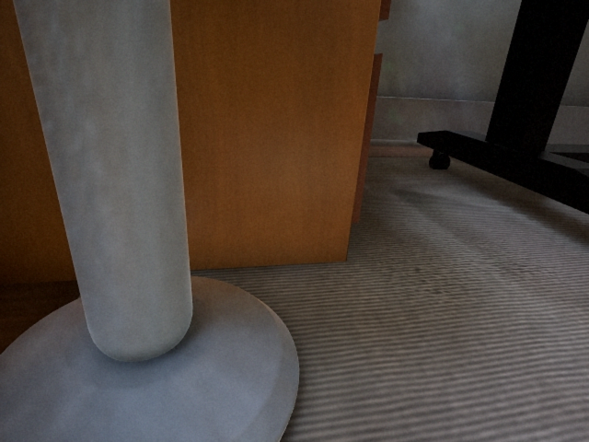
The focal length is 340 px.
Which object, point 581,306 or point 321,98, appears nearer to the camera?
point 321,98

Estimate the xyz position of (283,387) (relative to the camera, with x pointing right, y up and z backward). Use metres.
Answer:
(-0.007, -0.116, -0.239)

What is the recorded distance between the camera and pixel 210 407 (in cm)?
20.7

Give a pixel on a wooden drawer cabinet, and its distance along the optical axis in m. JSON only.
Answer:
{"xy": [365, 149], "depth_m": 0.399}

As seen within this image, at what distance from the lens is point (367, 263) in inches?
17.82

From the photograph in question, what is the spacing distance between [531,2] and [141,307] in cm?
77.9

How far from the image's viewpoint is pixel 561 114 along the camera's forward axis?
1.381 m

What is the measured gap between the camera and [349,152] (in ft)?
1.296

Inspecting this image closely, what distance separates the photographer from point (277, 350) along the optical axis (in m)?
0.261

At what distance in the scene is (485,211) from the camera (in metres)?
0.665

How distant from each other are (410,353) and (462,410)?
0.197ft

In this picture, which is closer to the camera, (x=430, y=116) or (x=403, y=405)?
(x=403, y=405)

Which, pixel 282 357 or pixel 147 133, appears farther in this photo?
pixel 282 357

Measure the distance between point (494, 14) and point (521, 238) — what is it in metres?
1.040

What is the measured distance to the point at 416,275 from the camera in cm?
43.2

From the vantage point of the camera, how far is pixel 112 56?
153mm

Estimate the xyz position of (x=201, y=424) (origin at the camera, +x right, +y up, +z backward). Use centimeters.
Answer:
(-5.4, -11.8, -19.9)

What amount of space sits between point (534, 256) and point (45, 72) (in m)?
0.588
